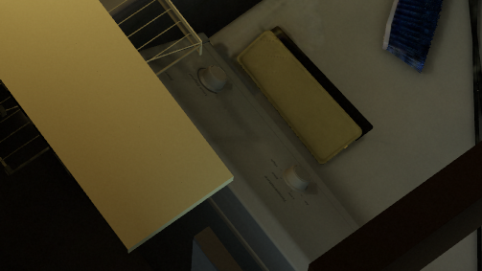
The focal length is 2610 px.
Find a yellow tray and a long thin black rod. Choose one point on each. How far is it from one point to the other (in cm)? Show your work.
Yellow tray: at (282, 79), depth ≈ 425.5 cm
Long thin black rod: at (476, 79), depth ≈ 427.6 cm
Difference in the image plane ≈ 31.8 cm
Depth difference = 427.6 − 425.5 = 2.1 cm
Straight-line distance = √(difference in the image plane² + depth difference²) = √(31.8² + 2.1²) = 31.9 cm
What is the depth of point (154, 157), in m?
3.332
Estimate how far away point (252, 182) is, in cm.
403.7
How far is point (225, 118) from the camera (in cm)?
411.1
